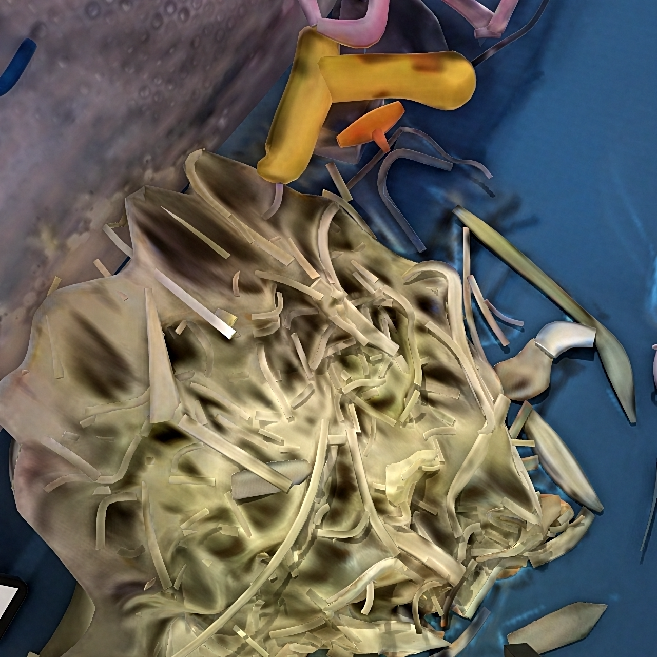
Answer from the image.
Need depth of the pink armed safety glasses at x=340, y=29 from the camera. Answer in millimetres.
346 millimetres
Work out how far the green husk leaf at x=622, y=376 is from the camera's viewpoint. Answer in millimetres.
317 millimetres
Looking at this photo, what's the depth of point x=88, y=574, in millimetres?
277 millimetres
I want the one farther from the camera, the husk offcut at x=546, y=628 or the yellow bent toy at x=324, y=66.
The yellow bent toy
